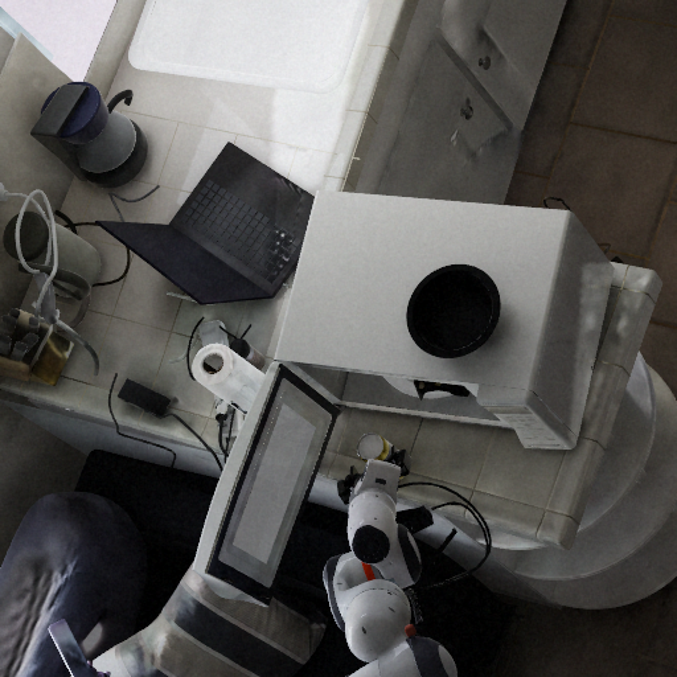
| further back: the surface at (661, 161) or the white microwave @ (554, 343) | The surface at (661, 161) |
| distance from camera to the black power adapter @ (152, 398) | 4.57 m |
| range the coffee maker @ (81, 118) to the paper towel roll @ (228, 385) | 0.75 m |
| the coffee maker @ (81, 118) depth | 4.61 m |
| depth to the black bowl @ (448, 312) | 4.05 m |
